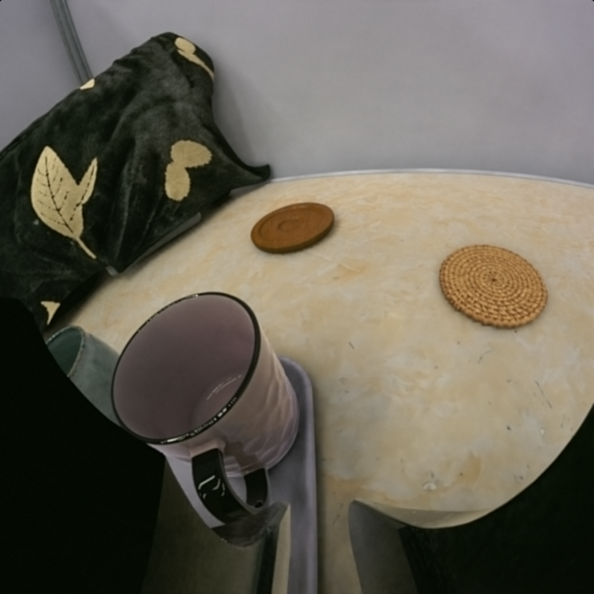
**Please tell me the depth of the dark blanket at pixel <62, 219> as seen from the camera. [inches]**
11.8

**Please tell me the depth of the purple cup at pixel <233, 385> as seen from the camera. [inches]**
8.2

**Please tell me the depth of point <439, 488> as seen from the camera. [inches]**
5.0

